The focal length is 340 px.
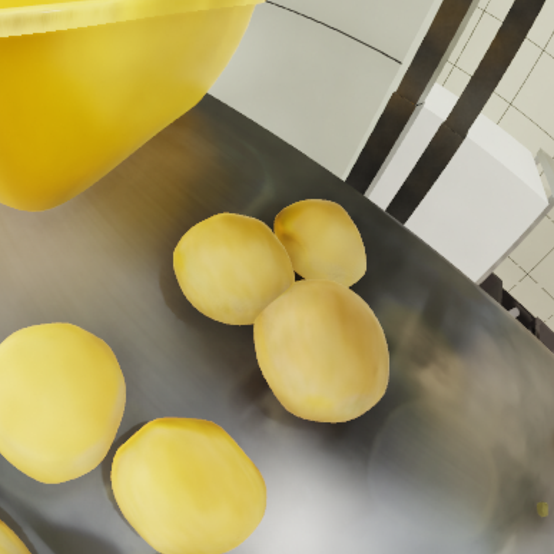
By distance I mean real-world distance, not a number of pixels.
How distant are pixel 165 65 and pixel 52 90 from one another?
52 millimetres

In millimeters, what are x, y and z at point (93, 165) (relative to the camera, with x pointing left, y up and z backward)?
(71, 42, -115)

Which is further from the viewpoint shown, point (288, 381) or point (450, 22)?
point (450, 22)

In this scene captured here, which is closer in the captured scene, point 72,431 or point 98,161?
point 72,431

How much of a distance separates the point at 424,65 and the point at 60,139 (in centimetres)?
53.2

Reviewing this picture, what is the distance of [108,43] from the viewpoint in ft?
0.239

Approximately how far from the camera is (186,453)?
72 mm

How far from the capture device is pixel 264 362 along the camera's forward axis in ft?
0.347

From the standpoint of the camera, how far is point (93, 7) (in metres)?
0.056

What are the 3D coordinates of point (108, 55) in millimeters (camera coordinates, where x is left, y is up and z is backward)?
(50, 63, -76)

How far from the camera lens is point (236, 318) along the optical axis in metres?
0.115

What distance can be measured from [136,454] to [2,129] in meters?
0.097

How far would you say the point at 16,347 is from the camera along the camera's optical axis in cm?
6.4

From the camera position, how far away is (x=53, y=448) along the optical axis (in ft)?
0.195

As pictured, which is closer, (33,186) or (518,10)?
(33,186)

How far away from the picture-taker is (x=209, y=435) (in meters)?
0.081

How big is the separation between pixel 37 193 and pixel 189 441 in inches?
3.92
